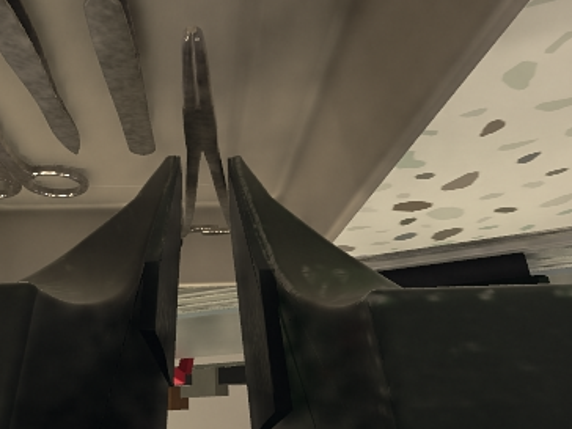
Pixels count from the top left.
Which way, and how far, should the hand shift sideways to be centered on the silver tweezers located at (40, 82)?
1.8 inches to the left
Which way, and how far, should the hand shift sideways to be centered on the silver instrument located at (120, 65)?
0.9 inches to the left
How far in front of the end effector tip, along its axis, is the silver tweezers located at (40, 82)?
0.7 inches
